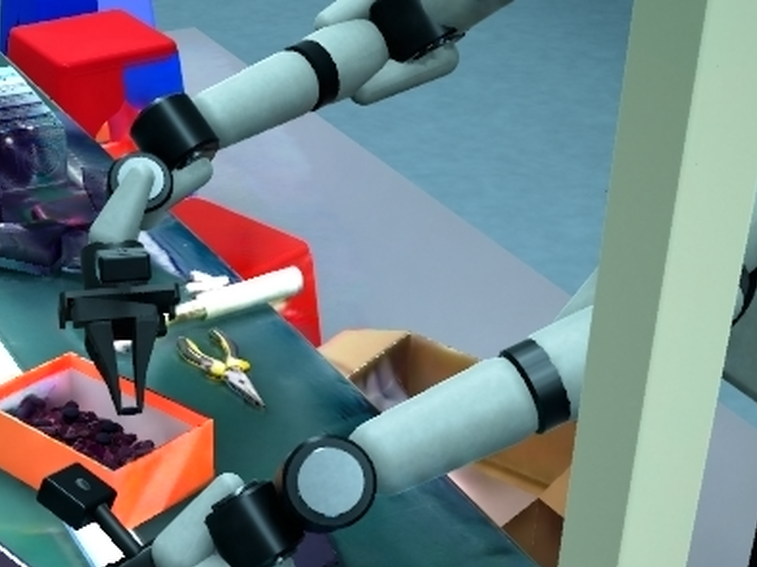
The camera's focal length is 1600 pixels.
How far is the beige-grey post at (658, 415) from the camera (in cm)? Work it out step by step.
Physical size ≈ 4.8 cm
Endpoints: (580, 402), (712, 424)
Size in the image = √((712 - 580)² + (424 - 402)²) = 134 px
Depth = focal length · physical size / size in the image = 1600 · 4.8 / 134 = 57.3 cm
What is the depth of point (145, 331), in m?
1.342
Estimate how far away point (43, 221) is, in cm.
178.8
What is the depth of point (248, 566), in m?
1.082
